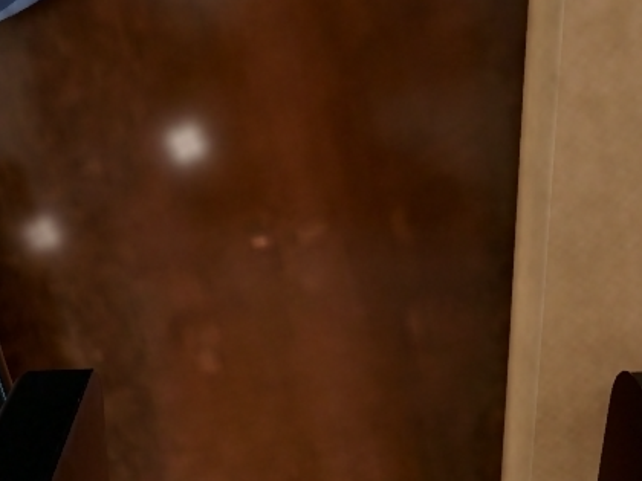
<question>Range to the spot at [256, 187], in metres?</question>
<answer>0.189 metres</answer>
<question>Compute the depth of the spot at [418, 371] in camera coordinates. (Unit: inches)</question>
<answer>8.0 inches</answer>
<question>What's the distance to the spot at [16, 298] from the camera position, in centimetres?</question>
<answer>19.5 centimetres</answer>
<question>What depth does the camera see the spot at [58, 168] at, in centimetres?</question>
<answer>18.7 centimetres</answer>
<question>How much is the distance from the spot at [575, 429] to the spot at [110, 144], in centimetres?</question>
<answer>11.1 centimetres</answer>
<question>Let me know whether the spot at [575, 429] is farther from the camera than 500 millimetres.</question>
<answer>no</answer>
